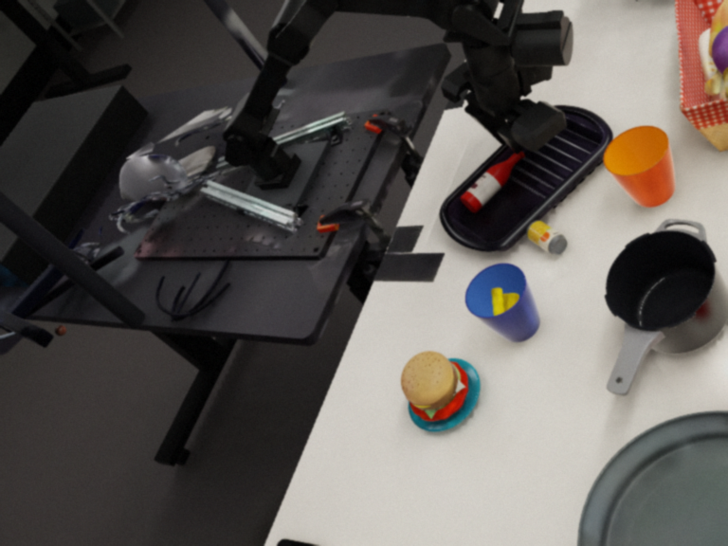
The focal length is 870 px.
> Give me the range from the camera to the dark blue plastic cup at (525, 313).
In this image, the depth of the dark blue plastic cup at (525, 313) is roughly 1.012 meters.
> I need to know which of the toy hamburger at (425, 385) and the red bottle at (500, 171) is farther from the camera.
Between the toy hamburger at (425, 385) and the red bottle at (500, 171), the greater distance from the camera belongs to the red bottle.
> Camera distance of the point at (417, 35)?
In camera coordinates, the point at (417, 35) has a depth of 3.052 meters.
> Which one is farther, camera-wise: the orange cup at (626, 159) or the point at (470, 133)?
Looking at the orange cup at (626, 159) and the point at (470, 133), the one further back is the point at (470, 133).
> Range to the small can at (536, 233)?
Along the camera's viewing axis, the small can at (536, 233) is 1.113 meters out.
